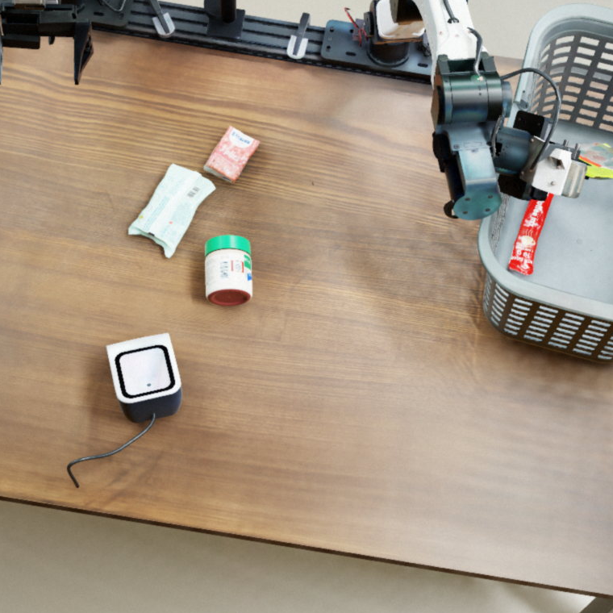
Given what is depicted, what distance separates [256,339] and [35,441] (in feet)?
1.111

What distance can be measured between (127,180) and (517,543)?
77.1cm

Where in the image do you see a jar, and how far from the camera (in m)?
[229, 275], 2.104 m

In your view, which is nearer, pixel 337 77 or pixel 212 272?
pixel 212 272

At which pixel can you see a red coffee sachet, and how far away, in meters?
[540, 209], 2.192 meters

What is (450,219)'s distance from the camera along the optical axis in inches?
87.47

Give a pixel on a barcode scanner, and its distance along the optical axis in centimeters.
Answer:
(139,361), 206.5 centimeters

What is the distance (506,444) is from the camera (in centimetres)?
209.2

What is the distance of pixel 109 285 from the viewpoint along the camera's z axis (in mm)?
2164

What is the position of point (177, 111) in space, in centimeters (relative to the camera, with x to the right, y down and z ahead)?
(-19.5, -29.4, 227.6)

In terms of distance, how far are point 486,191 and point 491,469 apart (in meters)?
0.510

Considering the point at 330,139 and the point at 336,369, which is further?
the point at 330,139

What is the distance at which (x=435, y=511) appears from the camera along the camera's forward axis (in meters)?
2.052

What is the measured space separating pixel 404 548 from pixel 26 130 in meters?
0.837

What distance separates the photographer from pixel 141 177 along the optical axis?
223.2 centimetres

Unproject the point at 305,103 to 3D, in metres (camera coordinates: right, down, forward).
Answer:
(-0.002, -0.308, 2.289)

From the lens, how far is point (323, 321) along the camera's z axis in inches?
84.78

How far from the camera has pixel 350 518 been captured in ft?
6.709

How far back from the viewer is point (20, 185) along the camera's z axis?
222.0cm
